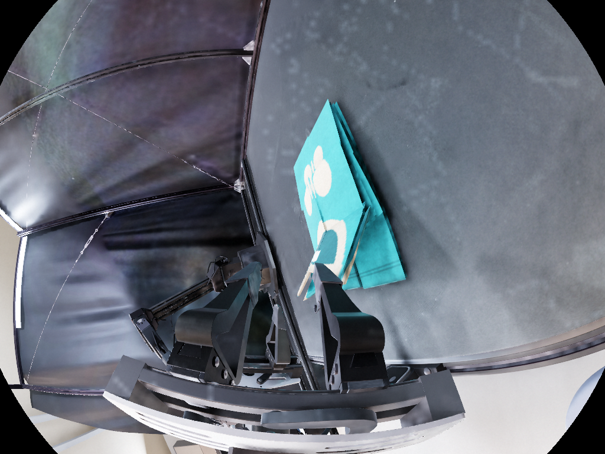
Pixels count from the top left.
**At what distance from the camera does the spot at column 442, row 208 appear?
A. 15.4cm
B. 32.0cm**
A. 15.4cm

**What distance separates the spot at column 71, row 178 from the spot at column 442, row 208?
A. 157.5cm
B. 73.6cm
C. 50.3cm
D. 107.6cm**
D. 107.6cm

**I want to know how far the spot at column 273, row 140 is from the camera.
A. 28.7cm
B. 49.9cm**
B. 49.9cm

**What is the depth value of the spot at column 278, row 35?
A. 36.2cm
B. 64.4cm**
A. 36.2cm

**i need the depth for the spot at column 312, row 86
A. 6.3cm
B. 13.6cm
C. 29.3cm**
C. 29.3cm

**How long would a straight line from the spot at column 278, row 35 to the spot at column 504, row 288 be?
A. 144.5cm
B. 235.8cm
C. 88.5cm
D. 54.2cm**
D. 54.2cm

